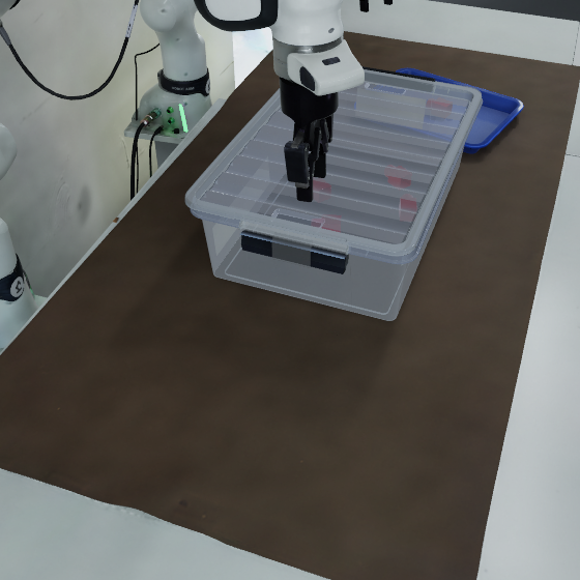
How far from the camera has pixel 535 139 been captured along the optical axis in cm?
179.5

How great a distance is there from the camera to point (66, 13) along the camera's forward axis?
2208 millimetres

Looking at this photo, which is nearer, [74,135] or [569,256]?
[569,256]

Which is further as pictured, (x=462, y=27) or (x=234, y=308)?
(x=462, y=27)

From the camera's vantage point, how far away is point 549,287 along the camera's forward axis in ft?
4.638

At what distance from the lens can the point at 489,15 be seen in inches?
92.84

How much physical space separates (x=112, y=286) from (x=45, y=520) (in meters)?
0.478

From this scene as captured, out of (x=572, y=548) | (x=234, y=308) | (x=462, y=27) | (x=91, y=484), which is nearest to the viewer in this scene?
(x=572, y=548)

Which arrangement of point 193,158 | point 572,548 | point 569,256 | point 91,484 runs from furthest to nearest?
point 193,158
point 569,256
point 91,484
point 572,548

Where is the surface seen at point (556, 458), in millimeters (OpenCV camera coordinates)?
(380, 240, 1133)

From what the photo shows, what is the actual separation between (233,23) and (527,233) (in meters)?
0.824

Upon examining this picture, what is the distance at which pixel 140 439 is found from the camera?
1.156 metres

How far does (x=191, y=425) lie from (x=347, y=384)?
25.0 cm

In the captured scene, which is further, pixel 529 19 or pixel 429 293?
pixel 529 19

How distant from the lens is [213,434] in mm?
1163

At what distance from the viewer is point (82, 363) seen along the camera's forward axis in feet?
4.176

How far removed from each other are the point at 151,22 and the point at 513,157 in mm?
868

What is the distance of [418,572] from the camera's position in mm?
997

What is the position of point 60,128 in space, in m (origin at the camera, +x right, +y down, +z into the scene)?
(-0.672, -0.471, 2.301)

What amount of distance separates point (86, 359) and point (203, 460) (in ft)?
0.941

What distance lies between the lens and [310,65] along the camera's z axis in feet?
3.041

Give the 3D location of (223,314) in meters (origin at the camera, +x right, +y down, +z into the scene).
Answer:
(-0.115, 0.042, 1.359)

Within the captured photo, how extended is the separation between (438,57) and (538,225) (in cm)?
77.0
